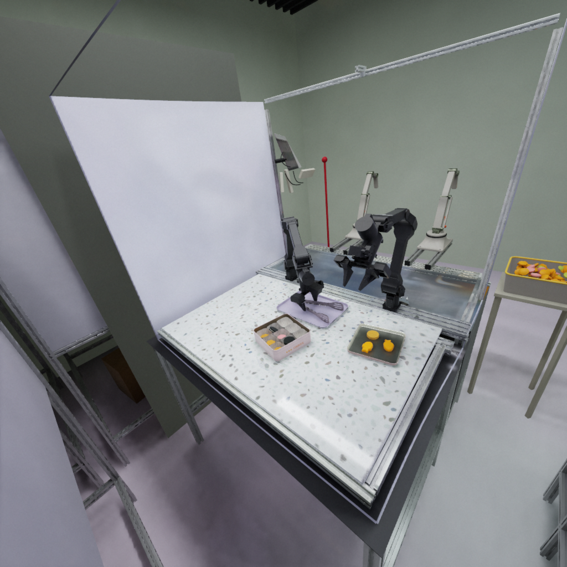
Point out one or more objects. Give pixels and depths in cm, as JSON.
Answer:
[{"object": "silver metal tray", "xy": [377, 349], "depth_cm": 98.8}, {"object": "pink box", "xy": [276, 354], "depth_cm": 98.1}]

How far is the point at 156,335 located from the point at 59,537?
36.77 inches

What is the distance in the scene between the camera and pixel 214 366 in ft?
3.334

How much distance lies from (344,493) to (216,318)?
888mm

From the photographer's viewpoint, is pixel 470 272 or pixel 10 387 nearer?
pixel 10 387

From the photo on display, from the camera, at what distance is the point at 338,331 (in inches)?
43.73

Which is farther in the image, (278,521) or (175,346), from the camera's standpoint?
(278,521)

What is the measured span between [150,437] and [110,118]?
1887 millimetres

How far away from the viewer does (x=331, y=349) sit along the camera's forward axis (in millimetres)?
1022

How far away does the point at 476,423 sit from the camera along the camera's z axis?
63.44 inches

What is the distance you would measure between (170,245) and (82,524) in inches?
40.15

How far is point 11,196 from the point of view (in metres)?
1.031

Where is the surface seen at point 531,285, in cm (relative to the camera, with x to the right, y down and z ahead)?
(126.1, 1.3, 132.9)

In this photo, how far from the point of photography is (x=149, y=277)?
1239 millimetres

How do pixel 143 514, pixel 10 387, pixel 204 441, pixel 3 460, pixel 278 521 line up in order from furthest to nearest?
pixel 204 441 > pixel 143 514 > pixel 278 521 > pixel 10 387 > pixel 3 460

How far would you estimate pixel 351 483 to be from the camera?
24.63 inches

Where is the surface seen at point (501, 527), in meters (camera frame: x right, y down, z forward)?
(0.993, 1.112, 1.193)

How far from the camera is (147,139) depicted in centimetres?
112.5
